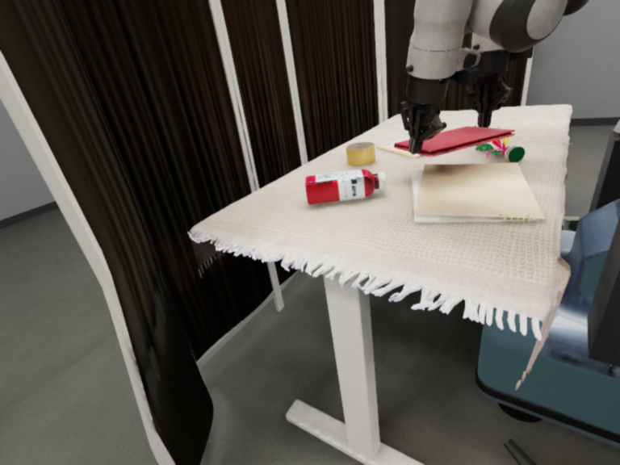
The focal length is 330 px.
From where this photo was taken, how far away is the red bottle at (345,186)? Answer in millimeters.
About 748 mm.
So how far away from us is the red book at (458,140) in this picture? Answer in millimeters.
About 732 mm.
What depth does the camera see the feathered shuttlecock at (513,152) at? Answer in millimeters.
About 823 mm.
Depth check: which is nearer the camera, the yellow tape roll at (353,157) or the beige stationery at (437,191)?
The beige stationery.
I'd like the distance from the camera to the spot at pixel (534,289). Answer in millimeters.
About 425 mm.
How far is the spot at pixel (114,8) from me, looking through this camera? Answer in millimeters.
About 812 mm.
